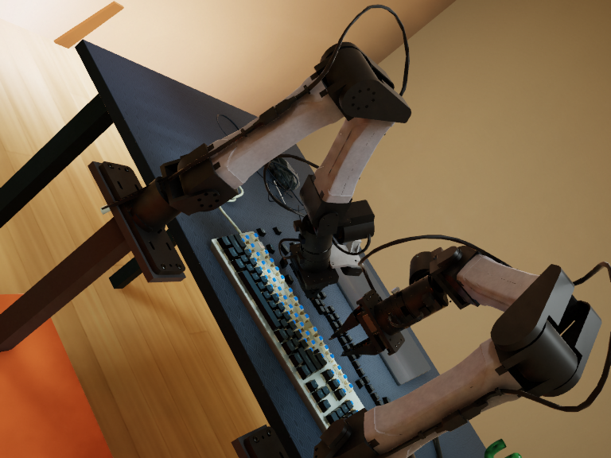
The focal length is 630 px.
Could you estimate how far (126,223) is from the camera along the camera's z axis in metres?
0.93

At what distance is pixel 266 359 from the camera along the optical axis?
3.374 feet

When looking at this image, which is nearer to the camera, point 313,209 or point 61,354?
point 313,209

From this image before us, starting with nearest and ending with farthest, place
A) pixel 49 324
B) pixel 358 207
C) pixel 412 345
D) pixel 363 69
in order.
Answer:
pixel 363 69 → pixel 358 207 → pixel 49 324 → pixel 412 345

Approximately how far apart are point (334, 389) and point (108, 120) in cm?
71.3

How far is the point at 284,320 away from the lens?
3.561ft

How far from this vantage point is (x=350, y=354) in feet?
3.46

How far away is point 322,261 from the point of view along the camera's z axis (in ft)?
3.76

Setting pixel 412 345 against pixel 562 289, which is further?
pixel 412 345

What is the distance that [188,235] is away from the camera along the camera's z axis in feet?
3.51

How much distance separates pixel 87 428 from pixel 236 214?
486 mm

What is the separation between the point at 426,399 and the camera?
763mm

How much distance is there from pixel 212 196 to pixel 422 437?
0.43 metres

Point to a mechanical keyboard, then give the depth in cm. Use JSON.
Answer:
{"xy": [252, 276], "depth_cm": 109.5}

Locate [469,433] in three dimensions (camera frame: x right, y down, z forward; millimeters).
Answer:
(428, 533, 1646)

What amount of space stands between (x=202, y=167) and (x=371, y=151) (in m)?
0.26

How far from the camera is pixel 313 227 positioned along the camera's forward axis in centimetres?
107.9

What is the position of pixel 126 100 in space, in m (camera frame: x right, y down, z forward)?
(-0.338, -0.243, 1.195)
